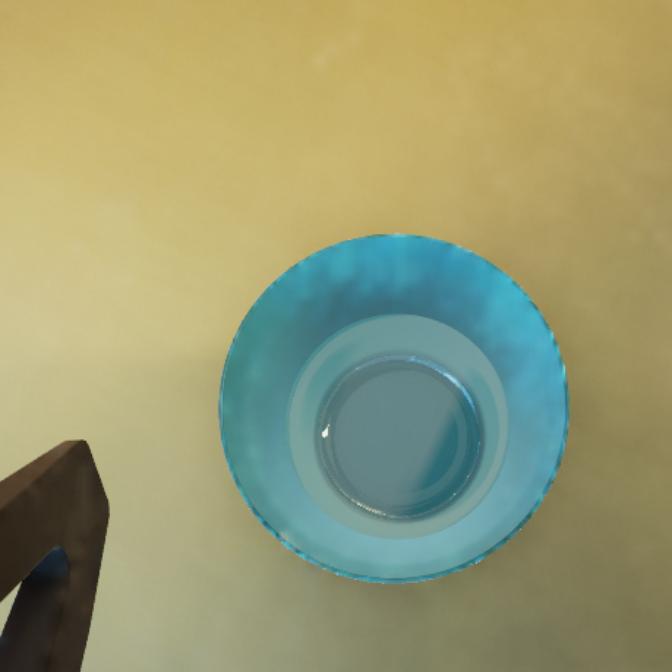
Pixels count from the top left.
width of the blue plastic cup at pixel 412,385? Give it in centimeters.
The width across the blue plastic cup at pixel 412,385 works out to 7.7cm.
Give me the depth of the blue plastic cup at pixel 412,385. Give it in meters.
Looking through the camera, the blue plastic cup at pixel 412,385 is about 0.221m away.
